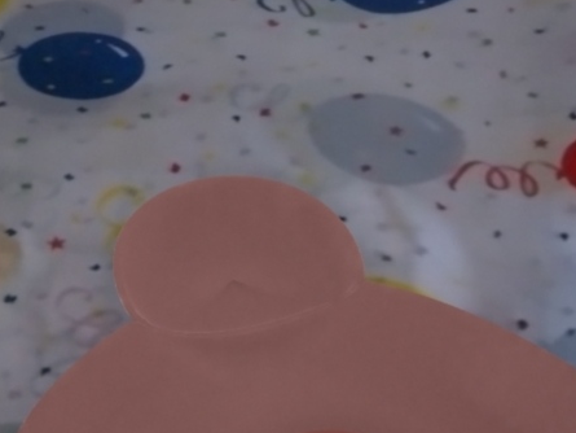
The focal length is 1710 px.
Q: Point <278, 280> and point <487, 389>: distance? Answer in cm.
A: Best guess: 7.3 cm.
Q: What is the distance between point <144, 328> and point <527, 393>, measured point to point? Answer in cm.
A: The distance is about 10.8 cm.
Q: Does point <527, 393> sit beyond the 32 cm mark from the camera? True or false?
A: true
